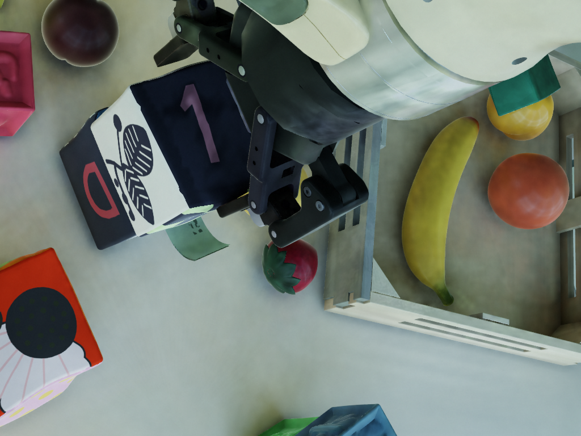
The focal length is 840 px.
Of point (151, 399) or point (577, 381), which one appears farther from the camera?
point (577, 381)

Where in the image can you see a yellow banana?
(450, 151)

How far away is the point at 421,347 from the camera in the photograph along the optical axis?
2.399ft

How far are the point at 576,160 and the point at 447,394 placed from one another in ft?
0.951

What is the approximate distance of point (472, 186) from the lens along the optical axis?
31.60 inches

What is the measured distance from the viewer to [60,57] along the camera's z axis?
23.33 inches

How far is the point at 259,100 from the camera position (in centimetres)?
37.2

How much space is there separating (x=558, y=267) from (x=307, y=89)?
0.564m

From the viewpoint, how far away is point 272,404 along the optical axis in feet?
2.107

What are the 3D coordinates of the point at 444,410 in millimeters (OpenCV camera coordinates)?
(133, 167, 728)

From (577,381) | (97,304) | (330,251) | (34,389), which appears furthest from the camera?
(577,381)

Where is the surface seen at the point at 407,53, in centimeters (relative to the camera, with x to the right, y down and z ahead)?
(4.1, -5.8, 29.4)

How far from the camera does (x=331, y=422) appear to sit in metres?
0.581

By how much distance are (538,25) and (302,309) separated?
17.26 inches

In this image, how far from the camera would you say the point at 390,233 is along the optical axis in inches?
28.95

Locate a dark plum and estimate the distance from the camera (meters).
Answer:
(89, 27), 0.579 meters

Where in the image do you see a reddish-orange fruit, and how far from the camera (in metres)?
(539,187), 0.754 metres

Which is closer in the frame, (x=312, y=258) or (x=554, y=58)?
(x=312, y=258)

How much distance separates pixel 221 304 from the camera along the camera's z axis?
0.640m

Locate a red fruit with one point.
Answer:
(283,276)

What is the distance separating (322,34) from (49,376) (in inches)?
11.03
